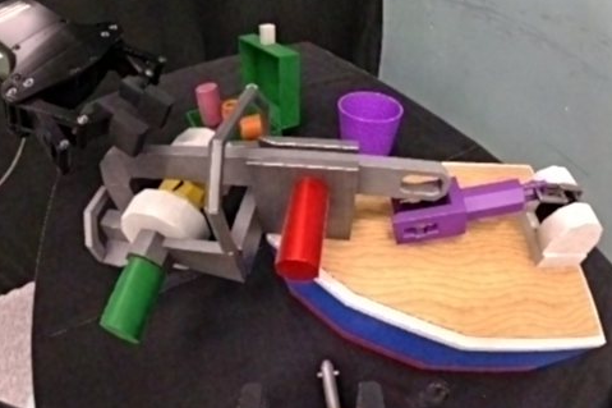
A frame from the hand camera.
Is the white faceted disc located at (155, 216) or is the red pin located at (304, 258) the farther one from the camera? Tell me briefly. I'd go with the white faceted disc.
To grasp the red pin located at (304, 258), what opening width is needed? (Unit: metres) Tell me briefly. That'd be about 0.016 metres.
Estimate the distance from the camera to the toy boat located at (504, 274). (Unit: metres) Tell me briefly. Approximately 0.143 metres.
